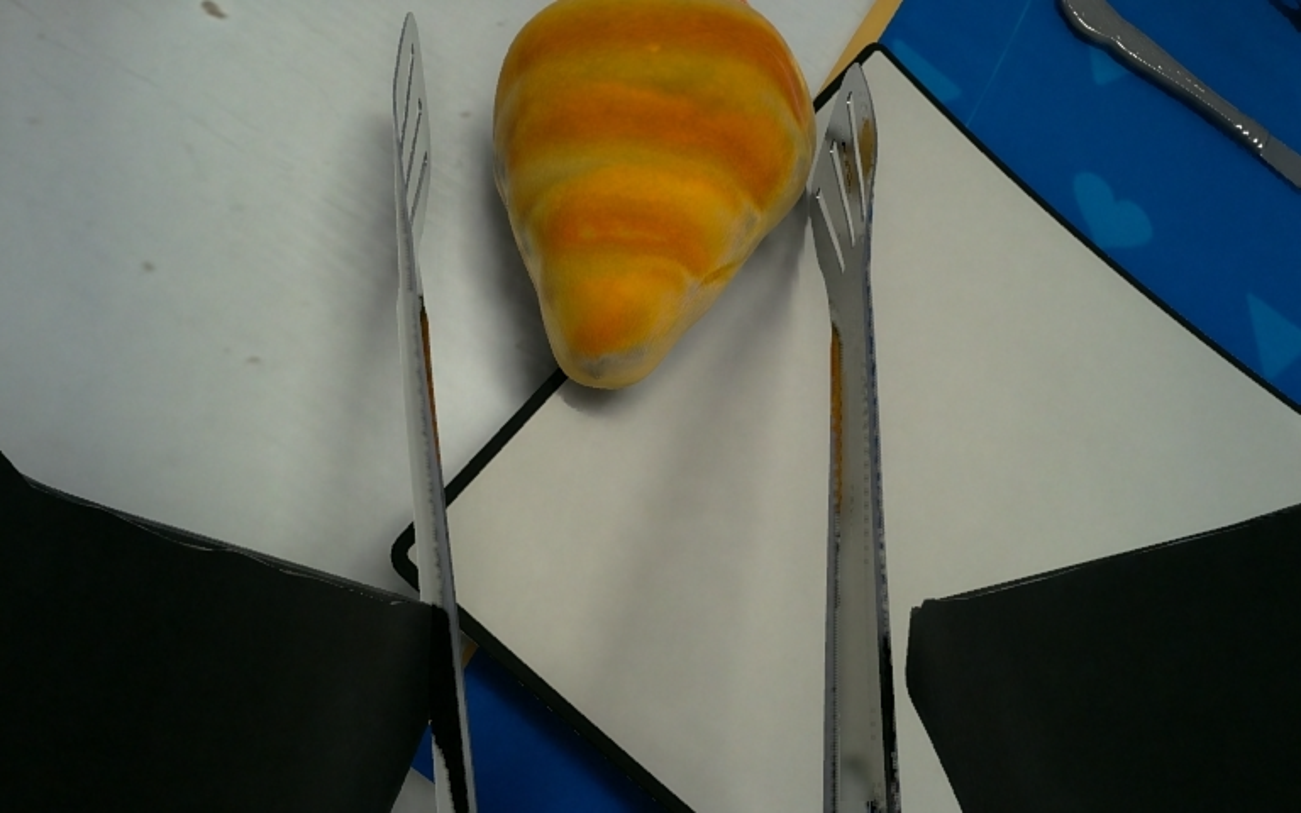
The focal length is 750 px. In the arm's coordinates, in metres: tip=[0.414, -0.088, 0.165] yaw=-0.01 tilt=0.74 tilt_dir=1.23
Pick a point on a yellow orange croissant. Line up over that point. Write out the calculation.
Yellow orange croissant: at (636, 246)
Where the gripper would land: (562, 634)
Error right in the picture ≈ 0.007 m
Error up in the picture ≈ 0.079 m
Picture right, in the arm's axes = (cos(yaw), sin(yaw)) = (cos(-0.01), sin(-0.01)) = (1.000, -0.010)
Picture up, in the arm's axes = (-sin(yaw), cos(yaw)) = (0.010, 1.000)
Move = error right · picture right + error up · picture up = 0.007 · (1.000, -0.010) + 0.079 · (0.010, 1.000) = (0.008, 0.079) m
Target = tip + move = (0.414, -0.088) + (0.008, 0.079) = (0.422, -0.009) m
Distance to move = √(0.008² + 0.079²) = 0.079 m
Lined up already (within 0.02 m)? 0.079 ≥ 0.02, so no
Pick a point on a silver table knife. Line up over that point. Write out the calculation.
Silver table knife: at (1112, 36)
Where the gripper would land: (562, 634)
Error right in the picture ≈ 0.222 m
Error up in the picture ≈ 0.238 m
Picture right, in the arm's axes = (cos(yaw), sin(yaw)) = (cos(-0.01), sin(-0.01)) = (1.000, -0.010)
Picture up, in the arm's axes = (-sin(yaw), cos(yaw)) = (0.010, 1.000)
Move = error right · picture right + error up · picture up = 0.222 · (1.000, -0.010) + 0.238 · (0.010, 1.000) = (0.224, 0.236) m
Target = tip + move = (0.414, -0.088) + (0.224, 0.236) = (0.638, 0.148) m
Distance to move = √(0.224² + 0.236²) = 0.325 m
Lined up already (within 0.02 m)? 0.325 ≥ 0.02, so no
